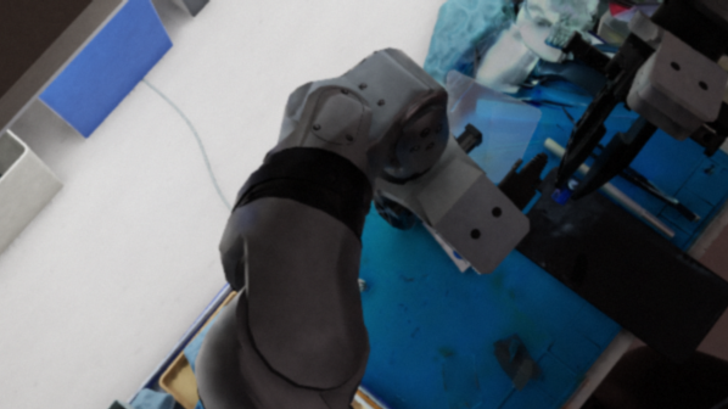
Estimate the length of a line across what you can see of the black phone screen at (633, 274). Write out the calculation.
True span ≈ 15.0 cm
Edges: (535, 203), (710, 329)
Apparent span = √((710 - 535)² + (329 - 203)²) = 216 px
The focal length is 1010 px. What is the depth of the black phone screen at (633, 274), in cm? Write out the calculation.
Depth = focal length · true span / apparent span = 1010 · 15.0 / 216 = 70.1 cm
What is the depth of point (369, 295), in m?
0.733
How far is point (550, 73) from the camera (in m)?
0.755
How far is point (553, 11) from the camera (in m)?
0.739
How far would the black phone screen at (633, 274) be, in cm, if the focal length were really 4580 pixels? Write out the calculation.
Depth = focal length · true span / apparent span = 4580 · 15.0 / 216 = 318.1 cm
